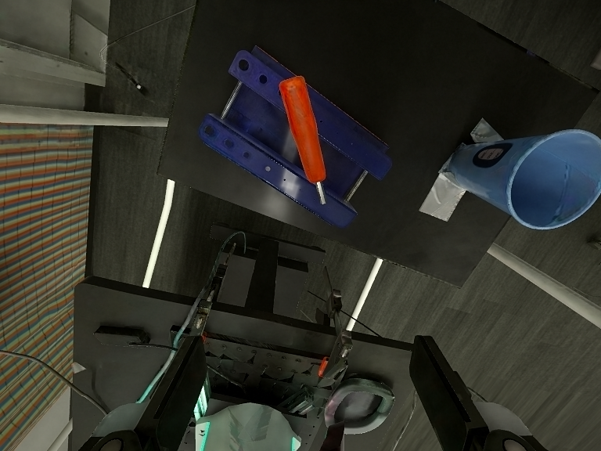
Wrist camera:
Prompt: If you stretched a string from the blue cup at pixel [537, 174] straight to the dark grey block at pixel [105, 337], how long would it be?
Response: 0.630 metres

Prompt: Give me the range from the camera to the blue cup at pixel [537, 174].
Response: 0.305 metres

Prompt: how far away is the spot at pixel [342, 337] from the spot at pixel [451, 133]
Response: 0.332 metres

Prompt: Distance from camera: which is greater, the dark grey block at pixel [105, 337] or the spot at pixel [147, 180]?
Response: The spot at pixel [147, 180]

